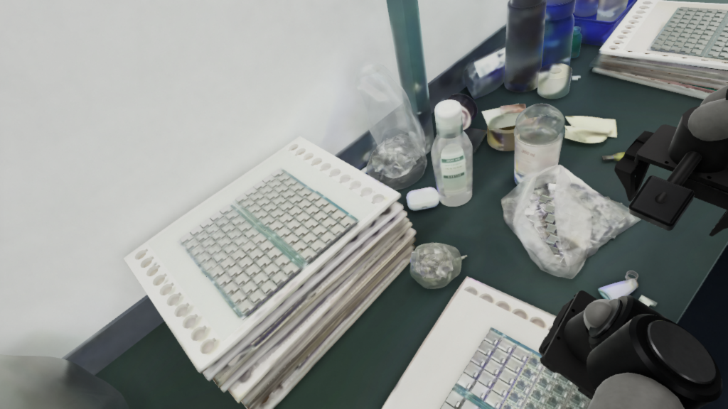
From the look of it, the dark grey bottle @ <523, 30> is 37.2 inches from the camera.
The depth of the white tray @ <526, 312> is 25.2 inches.
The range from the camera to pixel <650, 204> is 16.3 inches.
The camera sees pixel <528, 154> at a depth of 29.8 inches.
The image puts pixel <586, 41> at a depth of 45.0 inches.
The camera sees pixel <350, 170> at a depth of 28.4 inches.
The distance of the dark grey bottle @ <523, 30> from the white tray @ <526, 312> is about 25.7 inches.
